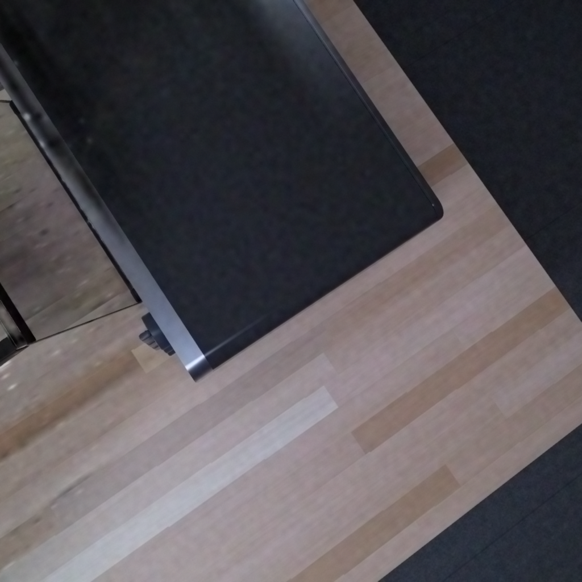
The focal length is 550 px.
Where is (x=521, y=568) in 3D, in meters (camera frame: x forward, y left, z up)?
(1.446, -0.604, -0.728)

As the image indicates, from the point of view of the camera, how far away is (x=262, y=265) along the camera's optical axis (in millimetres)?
470

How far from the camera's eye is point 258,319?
0.465 m

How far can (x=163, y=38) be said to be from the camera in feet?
1.585

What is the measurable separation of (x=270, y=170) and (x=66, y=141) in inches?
6.82

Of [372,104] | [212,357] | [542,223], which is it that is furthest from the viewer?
[542,223]

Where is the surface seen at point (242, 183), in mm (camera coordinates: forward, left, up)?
(476, 42, 92)

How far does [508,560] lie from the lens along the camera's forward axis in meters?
1.445

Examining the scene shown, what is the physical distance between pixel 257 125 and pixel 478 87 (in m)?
1.328

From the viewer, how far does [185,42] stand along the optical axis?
0.484 metres

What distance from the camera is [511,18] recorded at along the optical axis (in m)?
1.631

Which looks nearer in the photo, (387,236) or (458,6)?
(387,236)

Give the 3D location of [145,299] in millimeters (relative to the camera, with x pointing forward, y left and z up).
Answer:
(459, 121, -7)

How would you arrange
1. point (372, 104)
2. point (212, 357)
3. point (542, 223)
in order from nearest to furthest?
point (212, 357) < point (372, 104) < point (542, 223)

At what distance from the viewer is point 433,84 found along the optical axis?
158.5 cm

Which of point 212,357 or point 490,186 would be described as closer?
point 212,357

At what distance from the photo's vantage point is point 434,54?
62.86 inches

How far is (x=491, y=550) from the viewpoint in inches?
56.89

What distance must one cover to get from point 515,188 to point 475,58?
0.401 m

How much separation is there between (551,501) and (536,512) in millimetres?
51

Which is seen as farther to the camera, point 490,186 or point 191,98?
point 490,186

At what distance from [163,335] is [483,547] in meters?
1.304

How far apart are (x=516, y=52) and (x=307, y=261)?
147.9 centimetres
